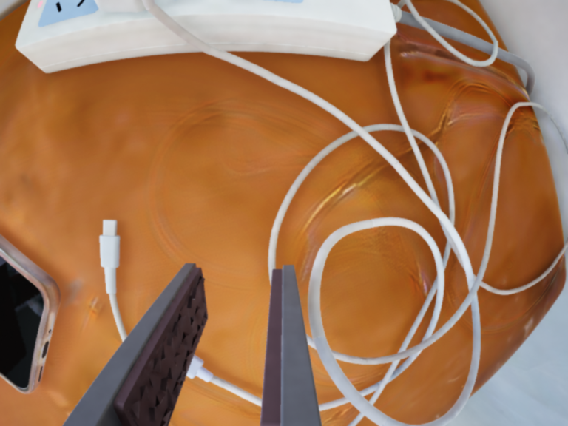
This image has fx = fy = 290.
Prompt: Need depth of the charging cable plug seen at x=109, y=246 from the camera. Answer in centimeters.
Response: 11.1 centimeters.

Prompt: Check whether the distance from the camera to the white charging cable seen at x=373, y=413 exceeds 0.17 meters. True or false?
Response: False.

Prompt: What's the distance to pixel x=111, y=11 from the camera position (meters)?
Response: 0.084 meters.

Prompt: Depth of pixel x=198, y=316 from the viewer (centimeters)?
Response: 7.6 centimeters.

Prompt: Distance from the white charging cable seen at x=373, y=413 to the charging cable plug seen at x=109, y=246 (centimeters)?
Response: 12.0 centimeters.

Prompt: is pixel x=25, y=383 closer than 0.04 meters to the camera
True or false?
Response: False.

